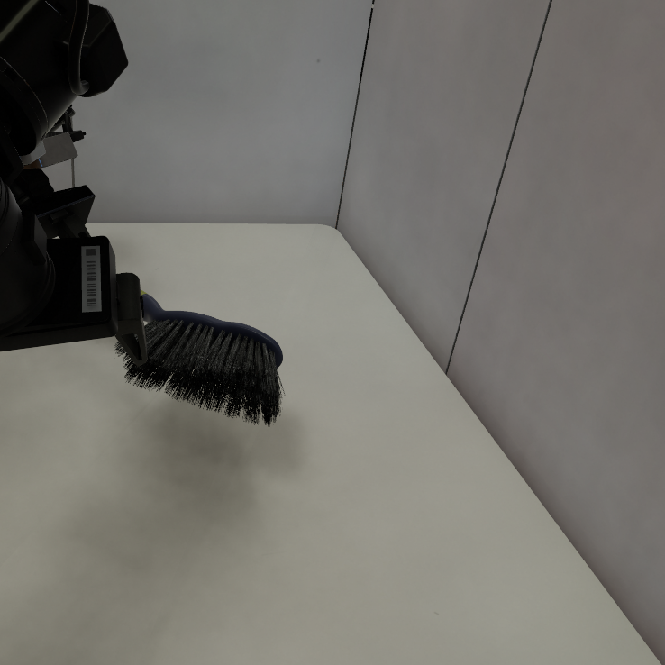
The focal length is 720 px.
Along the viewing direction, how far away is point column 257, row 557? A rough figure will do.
57 cm
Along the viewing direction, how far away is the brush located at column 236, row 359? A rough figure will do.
57 cm
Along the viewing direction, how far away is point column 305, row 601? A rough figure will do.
54 cm
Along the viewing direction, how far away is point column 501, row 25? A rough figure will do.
71 cm
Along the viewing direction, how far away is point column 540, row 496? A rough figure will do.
69 cm
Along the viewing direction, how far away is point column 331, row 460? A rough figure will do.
68 cm
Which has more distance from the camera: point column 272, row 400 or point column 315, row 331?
point column 315, row 331
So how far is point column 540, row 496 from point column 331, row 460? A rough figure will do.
20 cm
